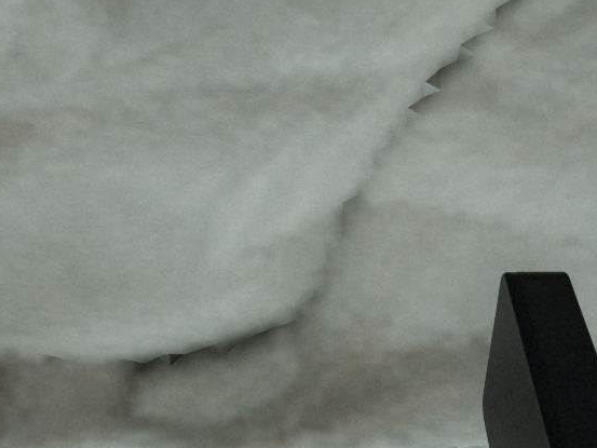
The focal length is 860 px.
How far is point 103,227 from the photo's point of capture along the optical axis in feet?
0.449

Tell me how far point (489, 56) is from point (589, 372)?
0.057 metres

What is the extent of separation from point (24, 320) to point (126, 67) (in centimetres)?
5.1

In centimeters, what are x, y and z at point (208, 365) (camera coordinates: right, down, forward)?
(-1.6, 2.6, 15.7)

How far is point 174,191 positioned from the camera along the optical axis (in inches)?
5.09

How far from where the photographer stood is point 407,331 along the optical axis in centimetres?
14.7

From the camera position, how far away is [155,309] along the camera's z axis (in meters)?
0.145

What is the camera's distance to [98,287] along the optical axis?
0.143m

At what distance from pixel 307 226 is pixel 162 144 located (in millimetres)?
29

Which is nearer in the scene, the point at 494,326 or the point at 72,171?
the point at 494,326

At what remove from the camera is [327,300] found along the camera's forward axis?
0.492ft

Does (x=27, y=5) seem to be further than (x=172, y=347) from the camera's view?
No

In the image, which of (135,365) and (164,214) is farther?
(135,365)

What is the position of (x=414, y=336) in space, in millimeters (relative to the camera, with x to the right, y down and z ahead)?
(20, 19, 147)

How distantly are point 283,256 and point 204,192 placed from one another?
0.020 metres

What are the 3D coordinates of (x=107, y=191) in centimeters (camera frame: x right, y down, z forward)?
(-2.9, -0.5, 13.2)

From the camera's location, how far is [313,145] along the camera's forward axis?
0.121 meters

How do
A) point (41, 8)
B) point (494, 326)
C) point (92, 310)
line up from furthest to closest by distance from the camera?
point (92, 310), point (41, 8), point (494, 326)

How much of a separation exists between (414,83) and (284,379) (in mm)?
58

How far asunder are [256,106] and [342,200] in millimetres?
30

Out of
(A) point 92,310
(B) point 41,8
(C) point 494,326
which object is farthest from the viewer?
(A) point 92,310

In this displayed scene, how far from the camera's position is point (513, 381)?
0.085 meters

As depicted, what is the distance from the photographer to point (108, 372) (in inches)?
6.14
